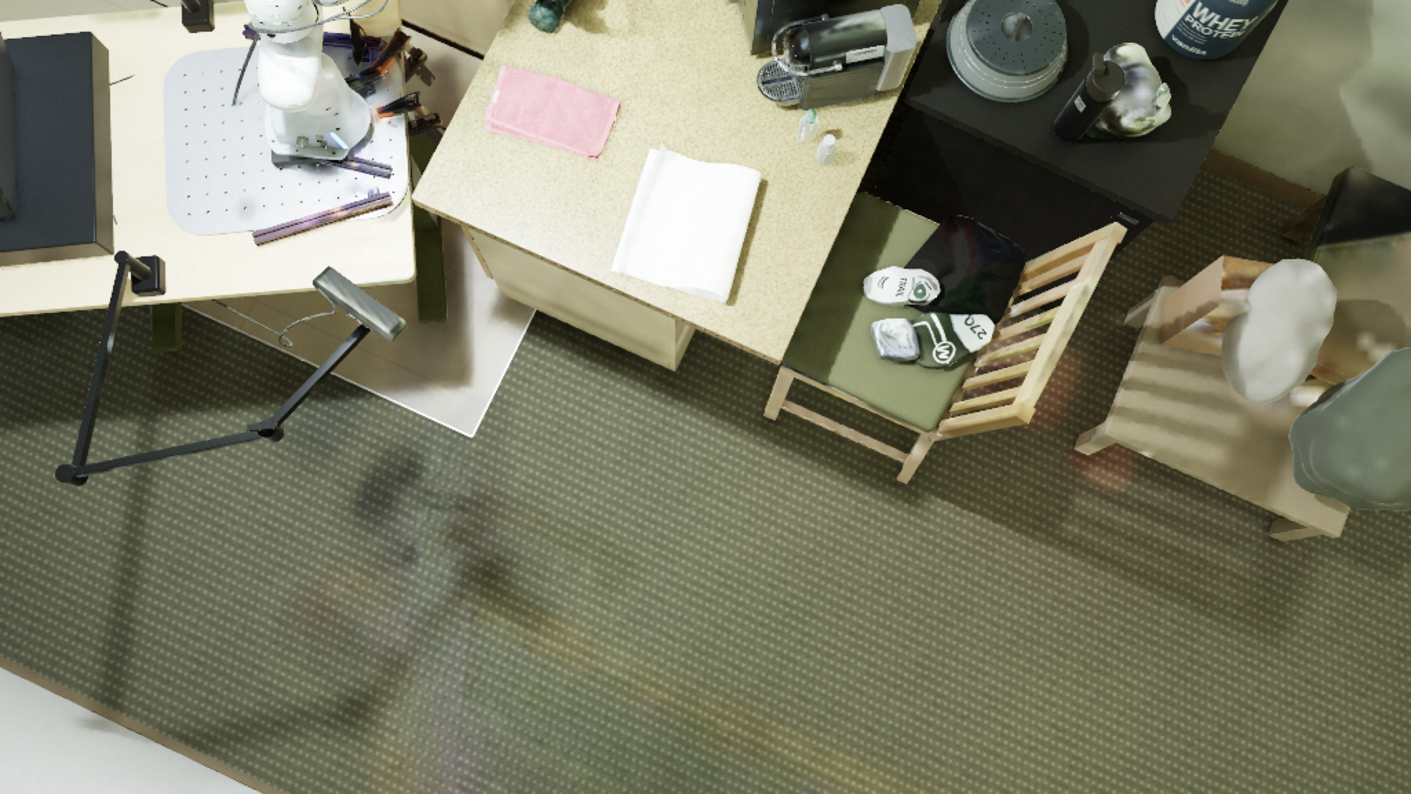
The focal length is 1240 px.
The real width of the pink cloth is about 0.15 m.
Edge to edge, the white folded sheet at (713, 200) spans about 0.25 m.
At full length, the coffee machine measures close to 0.34 m.
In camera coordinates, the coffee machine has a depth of 2.45 m.
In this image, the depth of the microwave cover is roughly 2.64 m.
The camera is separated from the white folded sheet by 2.57 m.
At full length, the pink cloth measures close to 0.26 m.
